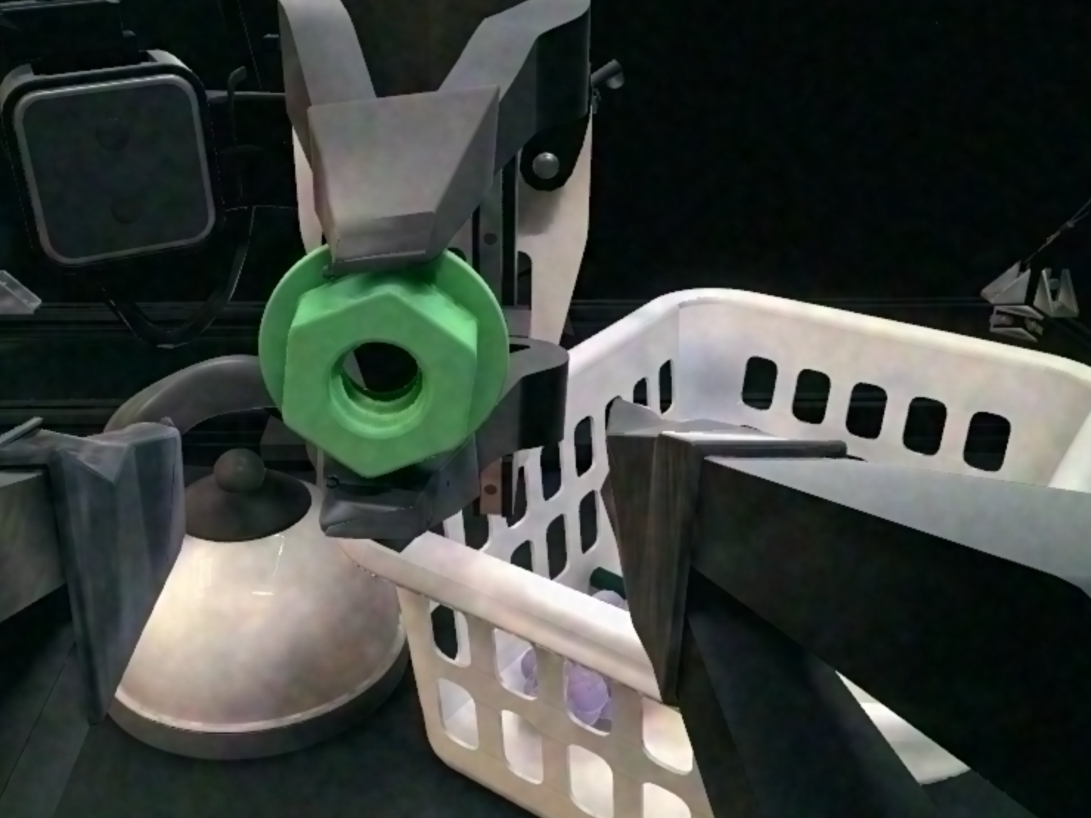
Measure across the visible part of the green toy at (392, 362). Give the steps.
Actual size ~ 3.4 cm
Edges: (259, 356), (507, 368)
Size in pixels = sqrt((507 - 259)**2 + (368 - 356)**2) = 248 px
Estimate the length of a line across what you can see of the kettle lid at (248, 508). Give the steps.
Actual size ~ 3.5 cm
Edges: (248, 450), (248, 540)
Size in pixels = 540 - 450 = 90 px
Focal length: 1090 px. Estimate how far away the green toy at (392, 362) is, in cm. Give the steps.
Distance = focal length * actual size / size in pixels = 1090 * 3.4 / 248 = 14.9 cm
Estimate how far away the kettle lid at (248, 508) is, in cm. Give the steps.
Distance = focal length * actual size / size in pixels = 1090 * 3.5 / 90 = 42.4 cm
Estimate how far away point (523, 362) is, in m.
0.204
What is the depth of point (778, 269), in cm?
78.3
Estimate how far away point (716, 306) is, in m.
0.512
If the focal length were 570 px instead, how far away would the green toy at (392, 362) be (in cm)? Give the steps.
Distance = focal length * actual size / size in pixels = 570 * 3.4 / 248 = 7.8 cm
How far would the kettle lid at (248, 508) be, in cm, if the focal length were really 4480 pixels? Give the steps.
Distance = focal length * actual size / size in pixels = 4480 * 3.5 / 90 = 174.2 cm
